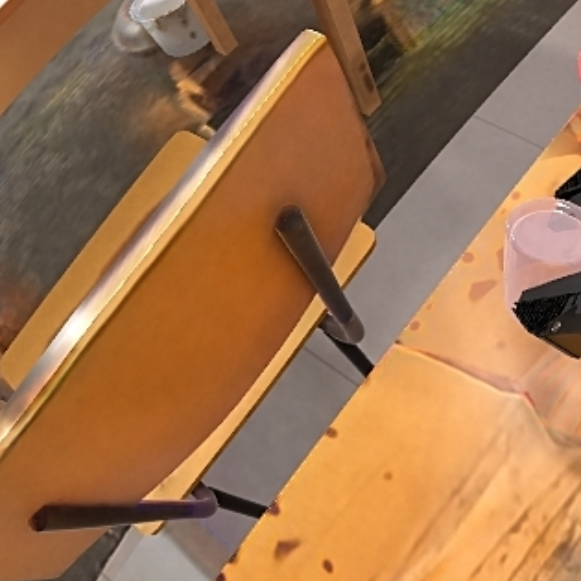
1. Is point (26, 403) nearer to the camera than the wooden chair at (135, 390), or the other way round?
Point (26, 403).
2. Tell me the distance from the viewpoint to the translucent cup at (530, 238).
About 320 millimetres from the camera.
3. the depth at point (299, 52)?
Looks like 344 millimetres.
4. Okay, point (10, 491) versus point (321, 142): which one's closer to the camera?
That's point (10, 491).
5. What's the camera depth reading for point (179, 430)?
Maybe 404 millimetres.
6. Depth reading at point (266, 388)?
I'd say 664 millimetres.
7. Estimate the camera's range to point (54, 465).
I'd say 328 millimetres.
